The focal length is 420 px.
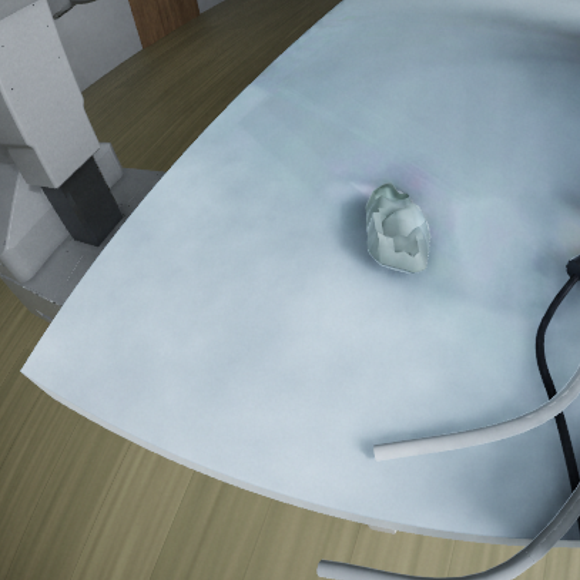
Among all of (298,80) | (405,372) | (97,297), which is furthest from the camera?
(298,80)

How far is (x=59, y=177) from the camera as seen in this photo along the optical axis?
2.738 ft

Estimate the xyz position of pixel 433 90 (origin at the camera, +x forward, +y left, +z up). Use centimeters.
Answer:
(24.0, -9.2, 12.9)

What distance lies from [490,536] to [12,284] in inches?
49.66

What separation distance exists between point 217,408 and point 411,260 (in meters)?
0.083

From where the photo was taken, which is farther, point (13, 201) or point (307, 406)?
point (13, 201)

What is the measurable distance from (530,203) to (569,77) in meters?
0.162

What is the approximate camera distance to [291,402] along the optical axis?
132mm

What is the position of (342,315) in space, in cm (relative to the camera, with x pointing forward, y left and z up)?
(14.9, -1.8, -0.9)

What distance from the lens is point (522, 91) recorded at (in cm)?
22.4

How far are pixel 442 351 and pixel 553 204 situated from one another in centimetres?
9.2

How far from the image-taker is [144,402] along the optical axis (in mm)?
142

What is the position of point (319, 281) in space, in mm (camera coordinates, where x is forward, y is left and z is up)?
(160, -11, 3)

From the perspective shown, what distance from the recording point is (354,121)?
229 mm

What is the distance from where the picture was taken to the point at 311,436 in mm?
123

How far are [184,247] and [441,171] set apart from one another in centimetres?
12.6

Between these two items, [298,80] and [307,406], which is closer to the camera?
[307,406]

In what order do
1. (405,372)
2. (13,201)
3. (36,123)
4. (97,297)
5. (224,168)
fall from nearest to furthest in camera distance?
(405,372), (97,297), (224,168), (36,123), (13,201)

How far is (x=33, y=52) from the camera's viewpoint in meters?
0.665

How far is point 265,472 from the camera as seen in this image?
11.9cm

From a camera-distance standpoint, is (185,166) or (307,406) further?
(185,166)

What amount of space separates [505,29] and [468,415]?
0.369 metres

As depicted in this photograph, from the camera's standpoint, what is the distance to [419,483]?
107 millimetres
